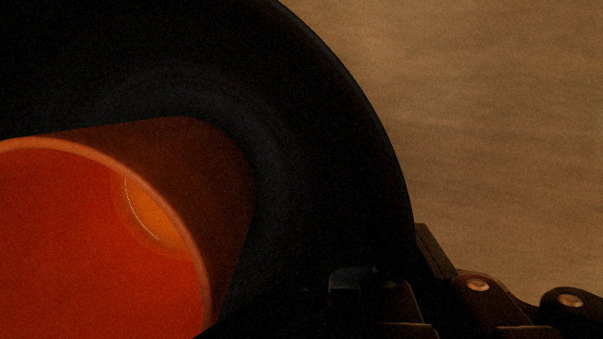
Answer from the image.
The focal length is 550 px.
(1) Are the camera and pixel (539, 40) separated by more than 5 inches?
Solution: yes
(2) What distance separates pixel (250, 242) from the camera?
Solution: About 21.7 centimetres from the camera.
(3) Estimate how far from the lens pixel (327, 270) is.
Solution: About 20.2 centimetres.
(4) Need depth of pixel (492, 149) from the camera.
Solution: 22.1 centimetres.
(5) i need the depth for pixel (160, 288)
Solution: It's 19.5 centimetres away.
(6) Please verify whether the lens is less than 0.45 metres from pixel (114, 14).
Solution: yes
